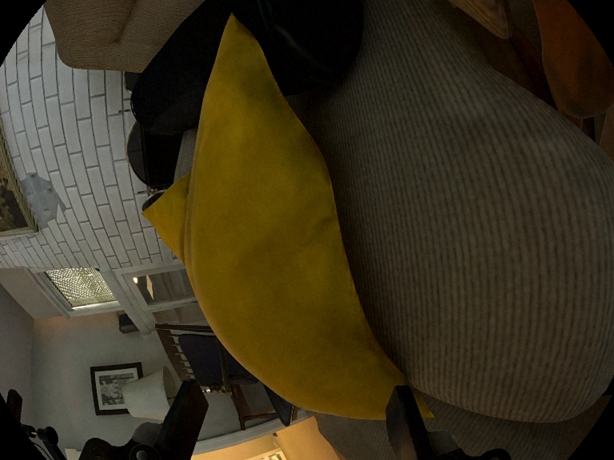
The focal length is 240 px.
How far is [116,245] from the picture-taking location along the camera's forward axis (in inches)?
40.23

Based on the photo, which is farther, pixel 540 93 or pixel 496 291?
pixel 540 93

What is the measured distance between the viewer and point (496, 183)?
97 millimetres

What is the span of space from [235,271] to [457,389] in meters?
0.196

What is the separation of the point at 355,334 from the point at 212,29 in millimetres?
323

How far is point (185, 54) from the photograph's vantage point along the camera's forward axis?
21.5 centimetres

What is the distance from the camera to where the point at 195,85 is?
0.256 m

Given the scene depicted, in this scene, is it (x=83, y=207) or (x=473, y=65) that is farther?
(x=83, y=207)

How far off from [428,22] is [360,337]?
0.243 meters

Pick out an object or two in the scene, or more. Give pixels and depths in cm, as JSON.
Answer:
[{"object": "wooden chair", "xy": [197, 348], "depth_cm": 93.3}, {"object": "lamp", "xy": [146, 390], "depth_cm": 103.7}, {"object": "yellow pillow", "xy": [325, 360], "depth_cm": 16.2}]

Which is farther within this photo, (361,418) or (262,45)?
(361,418)

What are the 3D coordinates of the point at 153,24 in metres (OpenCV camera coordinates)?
(-0.288, -0.385, 0.261)

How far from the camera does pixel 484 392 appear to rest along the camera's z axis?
0.310 ft

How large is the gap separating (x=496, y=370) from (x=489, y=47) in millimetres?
340

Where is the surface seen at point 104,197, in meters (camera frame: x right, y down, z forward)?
(-0.946, -0.151, 0.829)

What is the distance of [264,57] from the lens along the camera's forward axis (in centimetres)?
15.4

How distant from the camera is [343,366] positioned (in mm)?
158

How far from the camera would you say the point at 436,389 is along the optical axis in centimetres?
12.7
